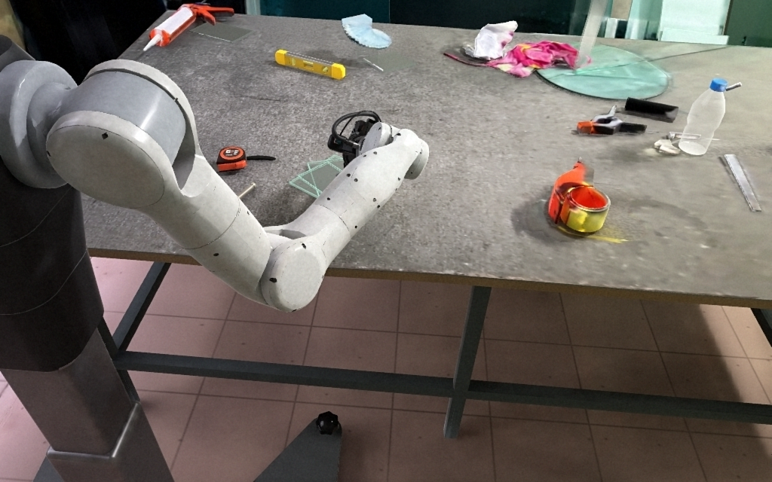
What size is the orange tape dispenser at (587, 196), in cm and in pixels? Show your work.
True size ≈ 11.6 cm
Endpoints: (554, 186), (610, 203)
Size in the image = sqrt((610 - 554)^2 + (203 - 186)^2) = 59 px
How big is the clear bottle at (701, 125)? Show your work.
True size ≈ 15.8 cm
Endpoints: (690, 154), (715, 91)
Size in the image = sqrt((715 - 690)^2 + (154 - 91)^2) = 68 px
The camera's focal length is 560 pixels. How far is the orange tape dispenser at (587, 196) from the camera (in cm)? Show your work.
Distance = focal length * true size / size in the image = 560 * 11.6 / 59 = 110.1 cm
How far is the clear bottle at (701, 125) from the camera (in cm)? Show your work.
Distance = focal length * true size / size in the image = 560 * 15.8 / 68 = 130.1 cm
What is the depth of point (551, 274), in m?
1.071
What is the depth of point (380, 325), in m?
1.963
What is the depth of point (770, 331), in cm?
169.8
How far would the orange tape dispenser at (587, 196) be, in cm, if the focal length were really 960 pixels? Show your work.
Distance = focal length * true size / size in the image = 960 * 11.6 / 59 = 188.7 cm
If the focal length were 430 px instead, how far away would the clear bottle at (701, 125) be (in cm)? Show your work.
Distance = focal length * true size / size in the image = 430 * 15.8 / 68 = 99.9 cm
